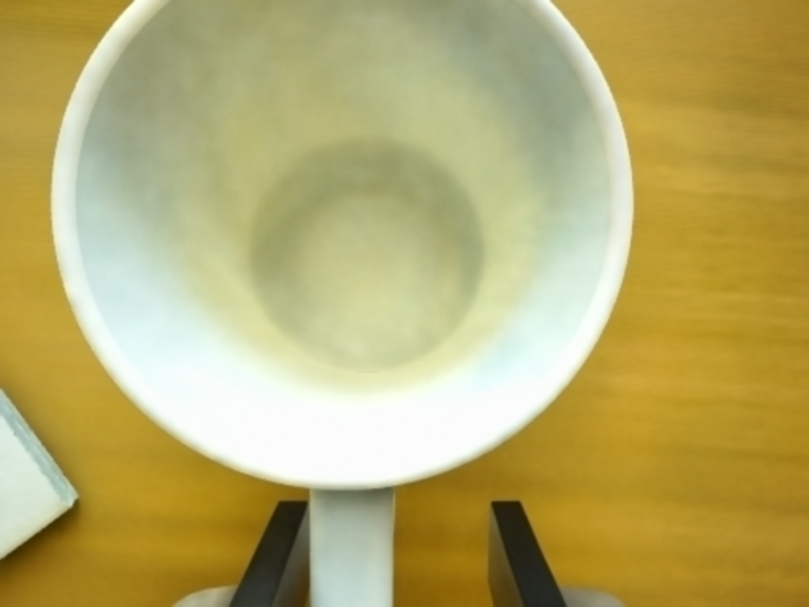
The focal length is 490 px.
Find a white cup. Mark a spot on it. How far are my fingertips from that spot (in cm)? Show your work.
Where the fingertips would meet: pixel (400, 533), depth ≈ 11.9 cm
White cup: pixel (457, 263), depth ≈ 16.1 cm
Ahead = object depth - fingertip depth = 16.1 - 11.9 = 4.2 cm
Right of the fingertips ≈ 1.8 cm
Down from the fingertips ≈ -6.9 cm
Distance = √(ahead² + right² + down²) = √(4.2² + 1.8² + (-6.9)²) = 8.3 cm
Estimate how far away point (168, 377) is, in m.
0.083
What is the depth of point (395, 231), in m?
0.164
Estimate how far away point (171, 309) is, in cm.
9.5
